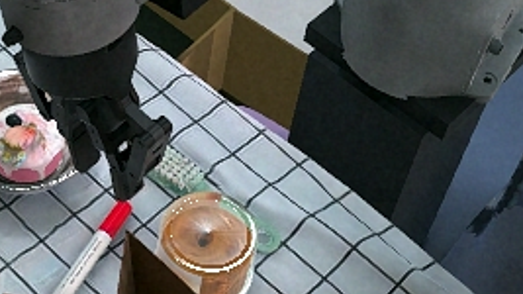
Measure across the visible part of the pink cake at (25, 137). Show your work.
Actual size: about 7.0 cm
Opposite edges: (25, 103), (25, 181)
Apparent size = 181 - 103 = 78 px
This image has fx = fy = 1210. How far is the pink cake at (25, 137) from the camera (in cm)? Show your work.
Depth = focal length * actual size / apparent size = 1210 * 7.0 / 78 = 108.6 cm
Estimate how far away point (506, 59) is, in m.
1.162
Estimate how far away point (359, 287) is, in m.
1.027
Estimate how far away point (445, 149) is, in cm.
124.3
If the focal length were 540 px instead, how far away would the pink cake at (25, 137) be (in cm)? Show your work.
Depth = focal length * actual size / apparent size = 540 * 7.0 / 78 = 48.5 cm
